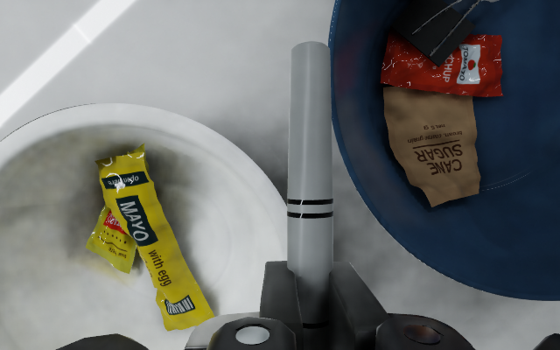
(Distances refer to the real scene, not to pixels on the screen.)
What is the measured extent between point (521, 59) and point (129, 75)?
20.8cm

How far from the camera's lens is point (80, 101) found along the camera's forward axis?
17.5 cm

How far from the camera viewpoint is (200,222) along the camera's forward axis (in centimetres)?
18.3

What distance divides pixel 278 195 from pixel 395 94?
0.09m

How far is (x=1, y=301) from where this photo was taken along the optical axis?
0.492ft

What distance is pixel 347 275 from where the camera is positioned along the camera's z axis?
0.07 metres

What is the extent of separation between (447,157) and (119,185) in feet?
0.55

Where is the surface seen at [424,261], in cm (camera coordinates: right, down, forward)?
(5.4, 3.2, 12.0)

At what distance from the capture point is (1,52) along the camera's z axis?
171 mm

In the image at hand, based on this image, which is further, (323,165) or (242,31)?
(242,31)

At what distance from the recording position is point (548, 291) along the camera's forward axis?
0.408 feet

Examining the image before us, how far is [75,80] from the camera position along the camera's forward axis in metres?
0.17

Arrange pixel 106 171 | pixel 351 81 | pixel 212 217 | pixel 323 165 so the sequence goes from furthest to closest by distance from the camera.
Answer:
pixel 212 217
pixel 106 171
pixel 351 81
pixel 323 165

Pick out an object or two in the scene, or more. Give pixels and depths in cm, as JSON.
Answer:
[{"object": "yellow sachet", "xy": [183, 310], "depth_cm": 18.0}, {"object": "ketchup sachet", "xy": [402, 66], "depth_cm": 16.2}, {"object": "brown sugar sachet", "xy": [437, 133], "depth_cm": 16.7}, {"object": "felt pen", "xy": [308, 136], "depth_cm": 7.6}, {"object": "binder clip", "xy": [436, 36], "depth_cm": 15.7}]

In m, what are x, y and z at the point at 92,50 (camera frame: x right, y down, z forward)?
(-0.100, -0.067, 0.171)

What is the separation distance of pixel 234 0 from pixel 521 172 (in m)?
0.18

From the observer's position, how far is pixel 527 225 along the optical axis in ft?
0.50

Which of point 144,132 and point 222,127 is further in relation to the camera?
point 222,127
